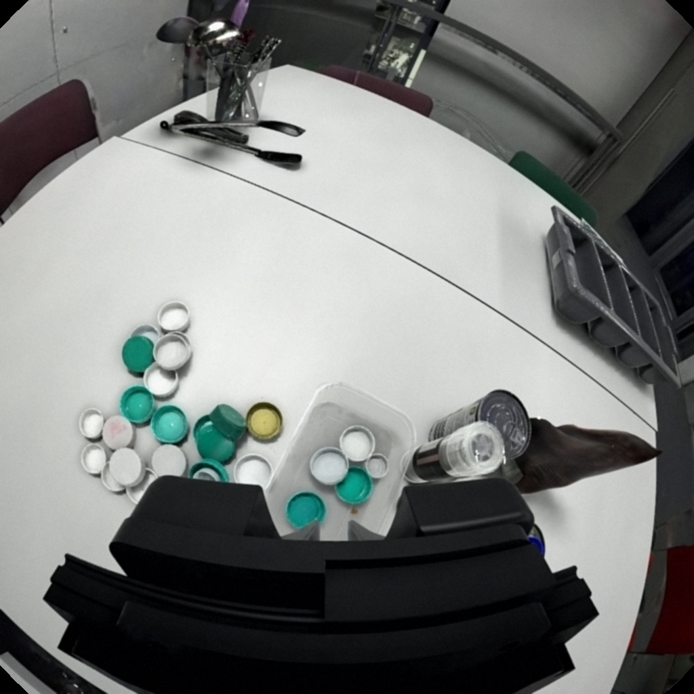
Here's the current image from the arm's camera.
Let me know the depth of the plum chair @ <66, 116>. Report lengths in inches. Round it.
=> 23 in
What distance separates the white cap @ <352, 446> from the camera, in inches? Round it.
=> 14 in
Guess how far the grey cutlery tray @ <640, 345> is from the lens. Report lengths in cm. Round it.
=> 51 cm
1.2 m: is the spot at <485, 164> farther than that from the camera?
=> no
